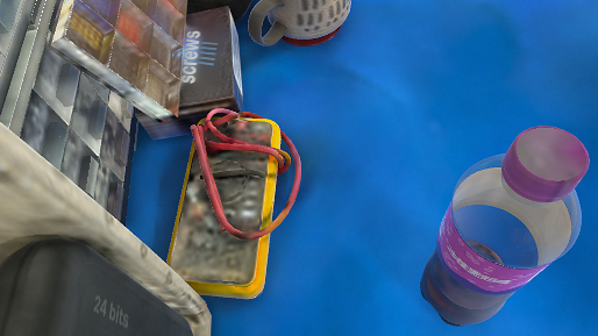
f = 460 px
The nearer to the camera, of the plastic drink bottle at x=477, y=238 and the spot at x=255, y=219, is the plastic drink bottle at x=477, y=238.
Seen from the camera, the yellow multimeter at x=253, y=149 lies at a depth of 0.423 m.
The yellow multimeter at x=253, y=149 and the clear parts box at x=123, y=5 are 0.186 m apart.
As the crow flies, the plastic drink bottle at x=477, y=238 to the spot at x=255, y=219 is 0.213 m.
